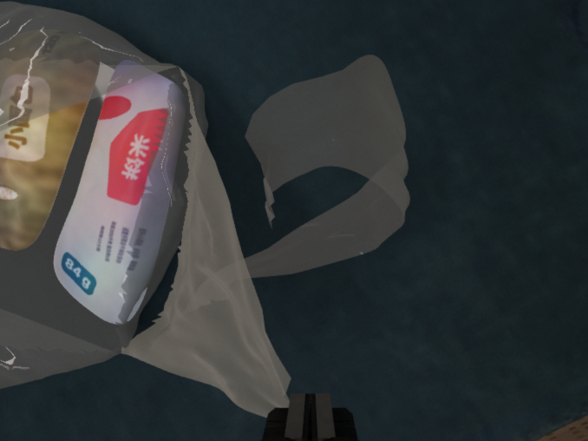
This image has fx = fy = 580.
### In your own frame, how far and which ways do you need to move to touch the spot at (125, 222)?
12.7 centimetres to the left, 5.2 centimetres up and 20.6 centimetres forward in the gripper frame.

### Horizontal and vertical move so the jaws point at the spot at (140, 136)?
Correction is 11.7 centimetres to the left and 11.0 centimetres up.

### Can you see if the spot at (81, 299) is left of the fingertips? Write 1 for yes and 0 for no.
1

